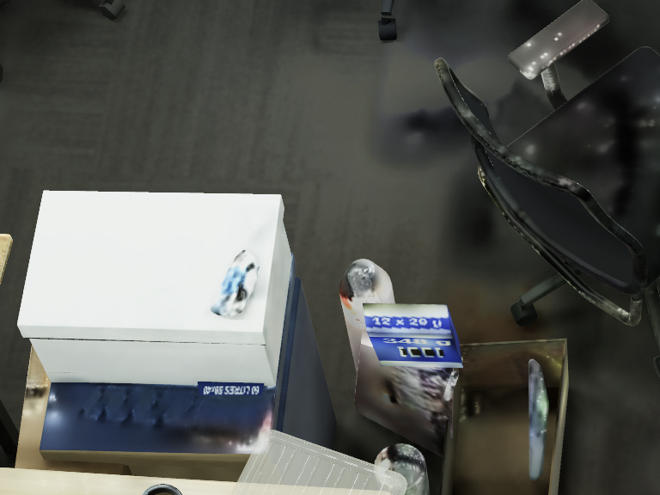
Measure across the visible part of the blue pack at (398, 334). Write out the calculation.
Real size ≈ 19.5 cm
Endpoints: (367, 334), (457, 336)
Size in the image = √((457 − 367)² + (336 − 334)²) = 90 px
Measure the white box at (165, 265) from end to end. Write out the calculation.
Real size ≈ 51.2 cm
Endpoints: (29, 262), (275, 269)
Size in the image = √((275 − 29)² + (269 − 262)²) = 246 px
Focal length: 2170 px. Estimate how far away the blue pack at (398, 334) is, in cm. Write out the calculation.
Depth = focal length × real size ÷ size in the image = 2170 × 19.5 ÷ 90 = 470.2 cm
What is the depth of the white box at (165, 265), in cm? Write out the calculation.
Depth = focal length × real size ÷ size in the image = 2170 × 51.2 ÷ 246 = 451.6 cm
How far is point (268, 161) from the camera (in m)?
5.698
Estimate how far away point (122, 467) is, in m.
4.518
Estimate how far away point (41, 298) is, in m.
4.396
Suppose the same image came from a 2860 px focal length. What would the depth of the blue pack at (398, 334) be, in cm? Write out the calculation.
Depth = focal length × real size ÷ size in the image = 2860 × 19.5 ÷ 90 = 619.7 cm
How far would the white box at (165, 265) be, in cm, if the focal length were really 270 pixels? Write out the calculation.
Depth = focal length × real size ÷ size in the image = 270 × 51.2 ÷ 246 = 56.2 cm
